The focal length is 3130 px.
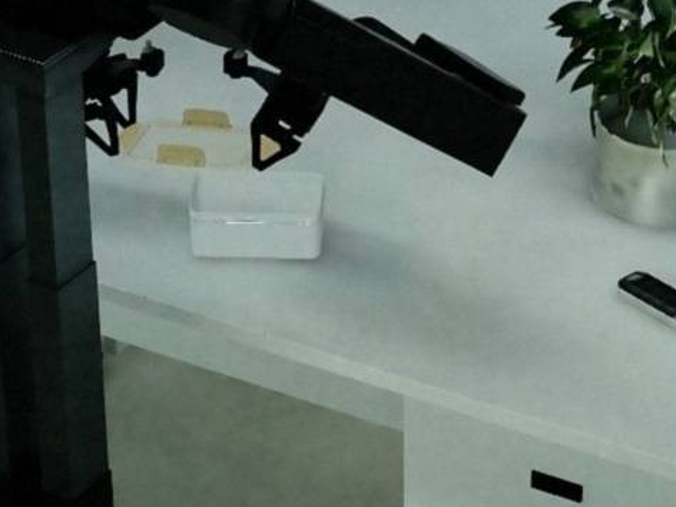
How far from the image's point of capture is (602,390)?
12.240 feet

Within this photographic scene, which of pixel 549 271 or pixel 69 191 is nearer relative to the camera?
pixel 69 191

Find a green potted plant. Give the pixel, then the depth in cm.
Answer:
(666, 128), 409.0 cm

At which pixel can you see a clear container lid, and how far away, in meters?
[208,148], 3.990 meters

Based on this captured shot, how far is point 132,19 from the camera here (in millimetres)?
3497

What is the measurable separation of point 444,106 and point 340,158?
634 mm

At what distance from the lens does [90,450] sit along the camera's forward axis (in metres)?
3.801

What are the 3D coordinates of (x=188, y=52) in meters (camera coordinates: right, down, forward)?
(-0.213, -0.287, 4.453)

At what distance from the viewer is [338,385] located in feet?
14.450

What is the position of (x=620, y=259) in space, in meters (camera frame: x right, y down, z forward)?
(0.360, 0.008, 3.976)

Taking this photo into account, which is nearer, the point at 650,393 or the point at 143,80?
the point at 650,393

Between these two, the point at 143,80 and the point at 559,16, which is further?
the point at 143,80

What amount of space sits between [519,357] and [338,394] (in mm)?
662

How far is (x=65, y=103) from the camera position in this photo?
11.617 feet

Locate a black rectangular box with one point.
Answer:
(629, 287)

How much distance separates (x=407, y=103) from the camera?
356.0cm

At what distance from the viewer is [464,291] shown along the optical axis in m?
3.917

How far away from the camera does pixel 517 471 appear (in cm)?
374.9

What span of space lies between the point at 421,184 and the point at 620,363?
1.585ft

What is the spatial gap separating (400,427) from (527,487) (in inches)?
25.44
